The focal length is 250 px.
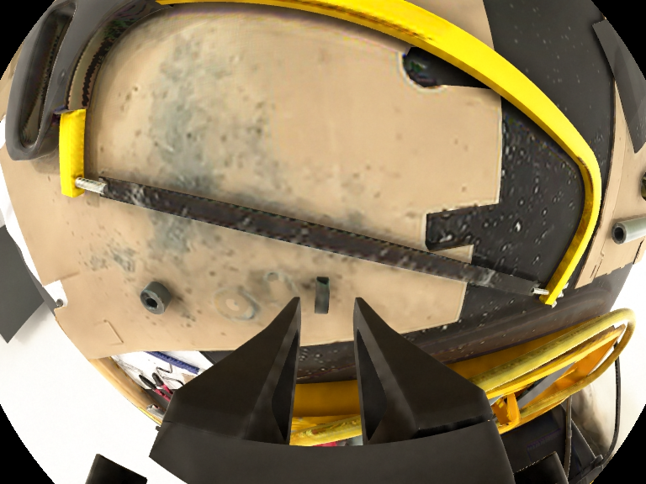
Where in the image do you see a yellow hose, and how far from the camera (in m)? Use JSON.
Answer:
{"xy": [554, 347], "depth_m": 0.109}

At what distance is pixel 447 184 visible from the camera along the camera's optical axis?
0.345 ft

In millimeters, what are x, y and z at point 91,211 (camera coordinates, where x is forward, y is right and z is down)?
(110, -148, -20)

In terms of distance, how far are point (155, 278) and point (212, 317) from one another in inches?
1.78

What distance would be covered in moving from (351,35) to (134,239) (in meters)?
0.155

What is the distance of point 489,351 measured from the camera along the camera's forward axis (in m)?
0.175

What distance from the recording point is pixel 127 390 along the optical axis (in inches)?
7.67

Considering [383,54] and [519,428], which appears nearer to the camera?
[383,54]

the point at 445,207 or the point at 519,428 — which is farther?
the point at 519,428

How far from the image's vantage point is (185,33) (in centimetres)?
7.1

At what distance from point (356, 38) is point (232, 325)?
6.74 inches

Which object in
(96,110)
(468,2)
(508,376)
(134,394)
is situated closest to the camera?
(468,2)

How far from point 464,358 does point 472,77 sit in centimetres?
20.8

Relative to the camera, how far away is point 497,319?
15.5 cm

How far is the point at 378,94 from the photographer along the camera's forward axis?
8.8cm

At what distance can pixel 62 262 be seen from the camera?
4.81 inches

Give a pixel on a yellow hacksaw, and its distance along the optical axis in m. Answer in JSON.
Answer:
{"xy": [503, 81], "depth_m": 0.070}

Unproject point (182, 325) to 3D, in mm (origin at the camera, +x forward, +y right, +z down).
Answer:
(151, -100, 60)

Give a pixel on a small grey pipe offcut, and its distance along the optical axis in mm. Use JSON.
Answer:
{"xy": [158, 301], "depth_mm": 126}

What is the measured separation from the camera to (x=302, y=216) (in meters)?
0.114
